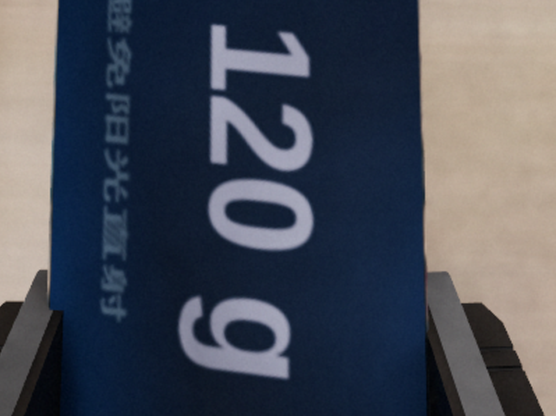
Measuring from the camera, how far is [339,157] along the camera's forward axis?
11.4cm

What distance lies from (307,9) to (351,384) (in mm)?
57

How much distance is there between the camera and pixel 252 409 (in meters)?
0.111

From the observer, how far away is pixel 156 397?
0.370 ft

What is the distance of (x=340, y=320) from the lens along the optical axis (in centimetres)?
11.2

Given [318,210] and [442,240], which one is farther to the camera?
[442,240]

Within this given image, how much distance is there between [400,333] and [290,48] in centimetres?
4.6

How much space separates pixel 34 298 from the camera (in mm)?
118

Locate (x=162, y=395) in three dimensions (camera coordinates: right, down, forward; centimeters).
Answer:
(-1.7, 2.8, 11.3)

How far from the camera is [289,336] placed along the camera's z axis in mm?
112

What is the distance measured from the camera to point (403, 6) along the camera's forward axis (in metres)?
0.116

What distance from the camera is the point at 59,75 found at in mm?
119

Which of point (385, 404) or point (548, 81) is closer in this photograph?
point (385, 404)

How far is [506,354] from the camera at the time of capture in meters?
0.113

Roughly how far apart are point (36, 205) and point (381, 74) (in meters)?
0.124

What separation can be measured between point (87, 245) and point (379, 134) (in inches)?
1.85

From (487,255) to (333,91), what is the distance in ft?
0.348

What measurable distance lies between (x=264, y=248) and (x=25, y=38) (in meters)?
0.133

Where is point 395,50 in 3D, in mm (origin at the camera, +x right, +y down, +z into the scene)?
(18, -24, 115)

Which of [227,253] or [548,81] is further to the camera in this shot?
[548,81]

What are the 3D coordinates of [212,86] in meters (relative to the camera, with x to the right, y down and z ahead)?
(-0.010, -0.019, 0.117)
